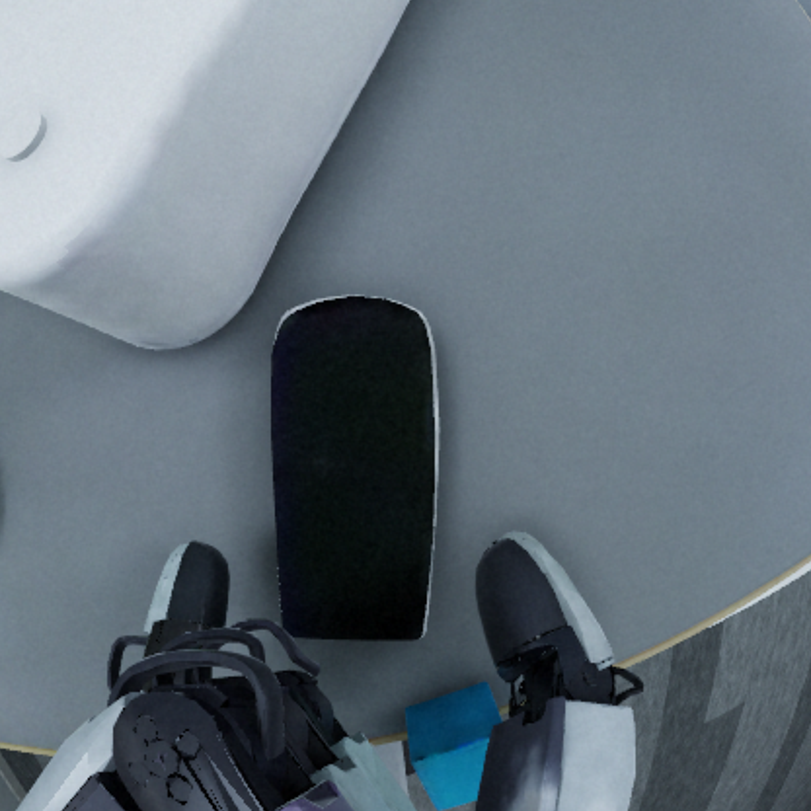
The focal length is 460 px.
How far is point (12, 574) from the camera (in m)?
0.18
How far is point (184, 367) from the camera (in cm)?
17.3
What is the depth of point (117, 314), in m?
0.12
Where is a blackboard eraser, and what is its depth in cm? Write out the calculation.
Position in the image: (375, 379)
Opposite edges: (272, 467), (438, 467)
Size in pixels = 438 - 272 = 166 px
Real size: about 5.3 cm
Depth = focal length * real size / size in pixels = 460 * 5.3 / 166 = 14.7 cm
